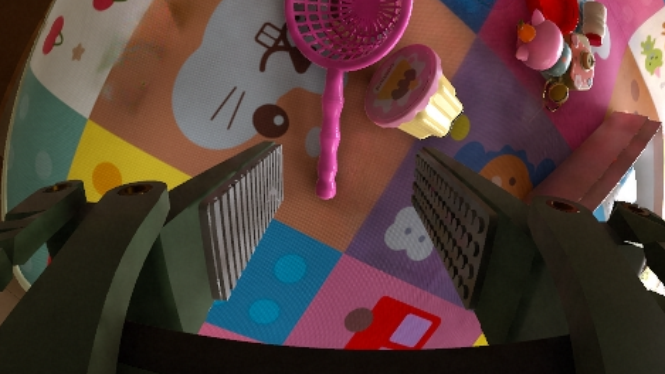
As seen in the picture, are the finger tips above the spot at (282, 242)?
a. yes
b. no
a.

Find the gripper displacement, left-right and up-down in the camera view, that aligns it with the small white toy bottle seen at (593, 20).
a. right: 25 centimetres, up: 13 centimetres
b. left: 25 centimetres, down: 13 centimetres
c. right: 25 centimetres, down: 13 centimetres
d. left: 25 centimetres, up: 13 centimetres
a.

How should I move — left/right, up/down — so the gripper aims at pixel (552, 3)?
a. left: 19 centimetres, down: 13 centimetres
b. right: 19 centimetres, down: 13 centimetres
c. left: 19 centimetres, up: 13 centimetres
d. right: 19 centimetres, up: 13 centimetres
d.

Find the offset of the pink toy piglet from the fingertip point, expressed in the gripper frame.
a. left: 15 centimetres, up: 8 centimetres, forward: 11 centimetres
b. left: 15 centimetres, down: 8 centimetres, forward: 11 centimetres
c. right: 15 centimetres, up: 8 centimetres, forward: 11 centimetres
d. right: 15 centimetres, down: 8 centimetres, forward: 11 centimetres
c.

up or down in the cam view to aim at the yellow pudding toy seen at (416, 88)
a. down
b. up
b.

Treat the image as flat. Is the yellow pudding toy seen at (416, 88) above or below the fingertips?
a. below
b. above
b.

